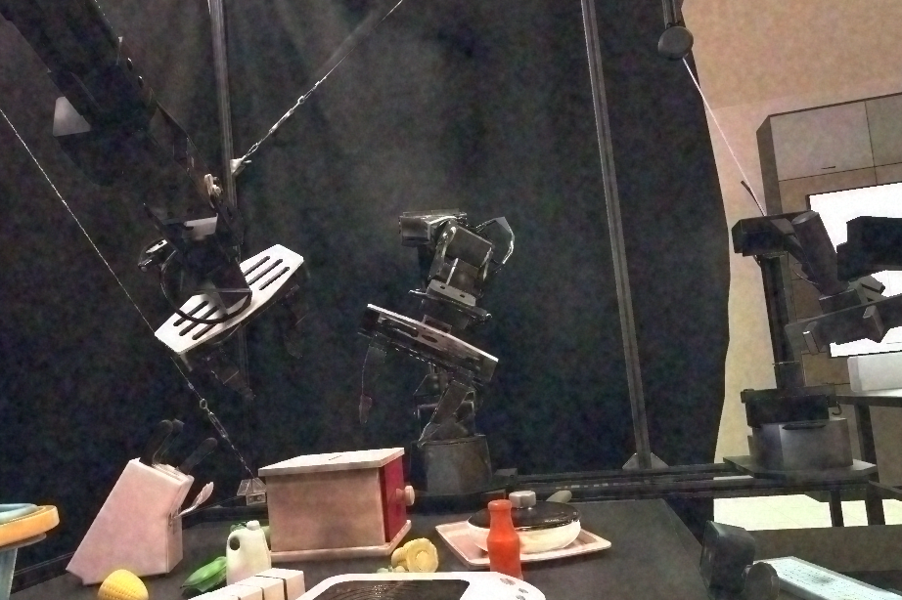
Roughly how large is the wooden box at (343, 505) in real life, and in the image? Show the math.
Physical size ≈ 17.3 cm
Edge pixels: (268, 512), (413, 500)
Apparent size = √((413 - 268)² + (512 - 500)²) = 145 px
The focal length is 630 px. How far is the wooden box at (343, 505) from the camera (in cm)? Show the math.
Distance = focal length · physical size / apparent size = 630 · 17.3 / 145 = 75.2 cm
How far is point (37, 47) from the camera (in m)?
0.35
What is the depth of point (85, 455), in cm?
86.2
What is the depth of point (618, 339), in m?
1.13
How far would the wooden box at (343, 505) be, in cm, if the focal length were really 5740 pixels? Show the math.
Distance = focal length · physical size / apparent size = 5740 · 17.3 / 145 = 684.8 cm
